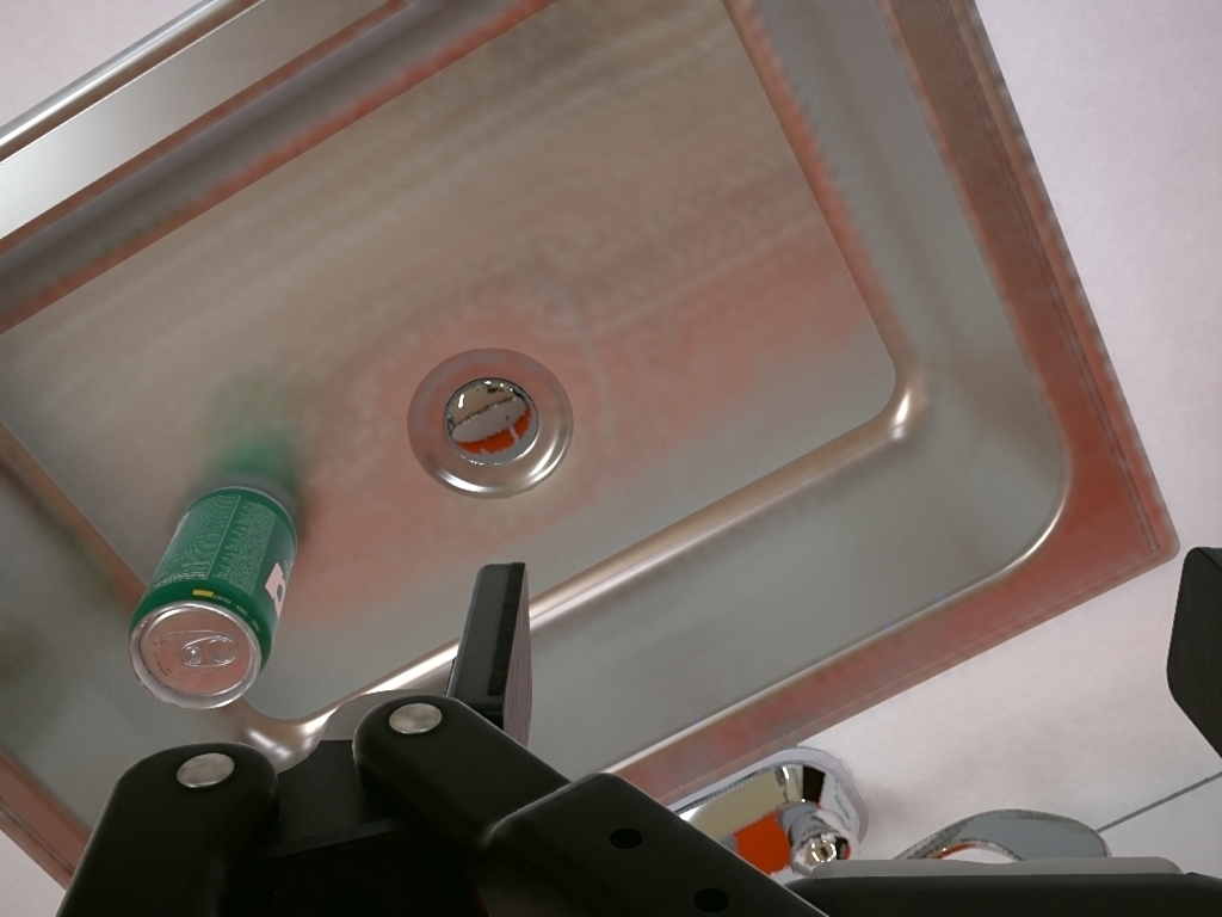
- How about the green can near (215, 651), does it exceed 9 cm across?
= nope
